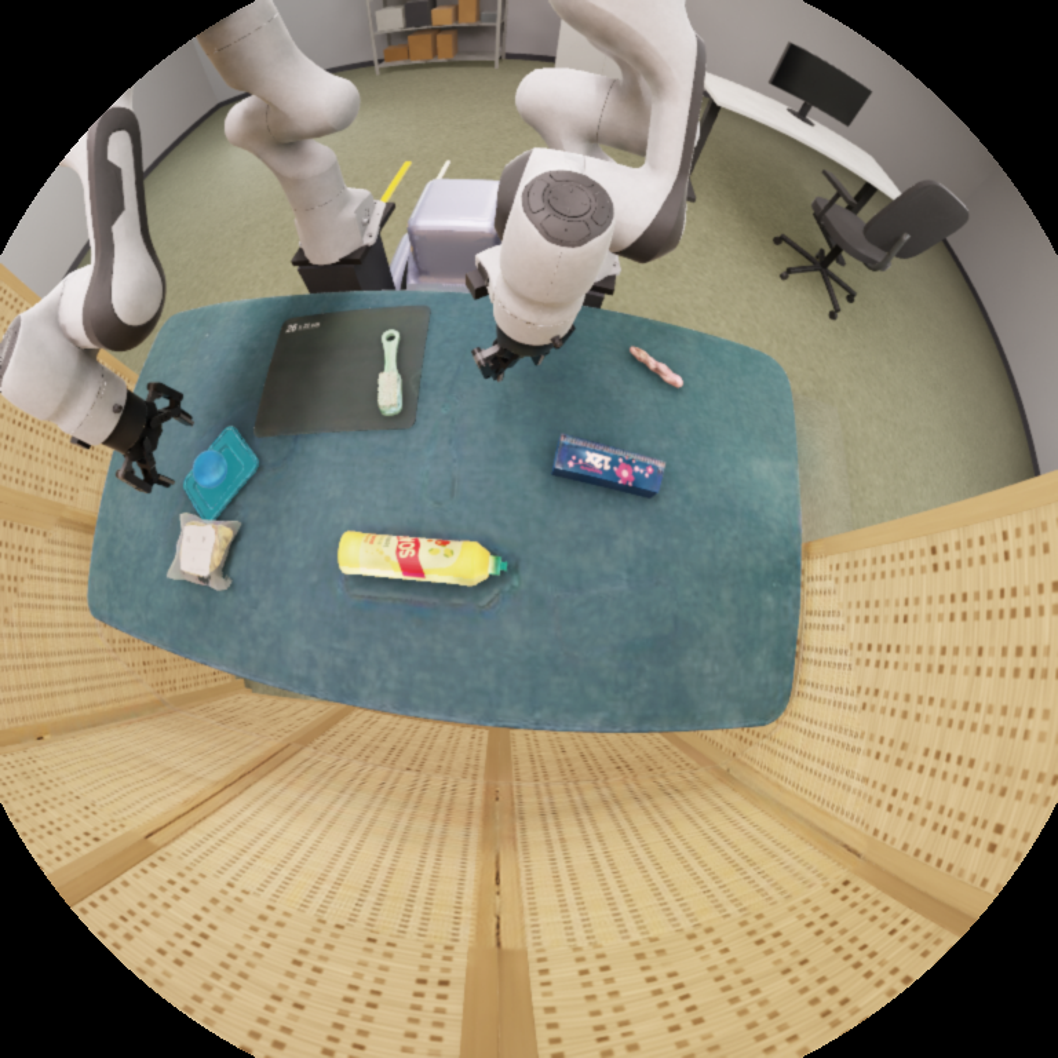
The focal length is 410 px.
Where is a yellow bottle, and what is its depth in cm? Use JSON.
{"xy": [433, 553], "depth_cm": 51.0}
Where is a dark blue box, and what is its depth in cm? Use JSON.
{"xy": [606, 462], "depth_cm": 57.2}
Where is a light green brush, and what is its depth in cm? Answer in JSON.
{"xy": [387, 408], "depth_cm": 58.7}
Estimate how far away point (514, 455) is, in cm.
60.1
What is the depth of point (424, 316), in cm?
63.2
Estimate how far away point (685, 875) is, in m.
0.383
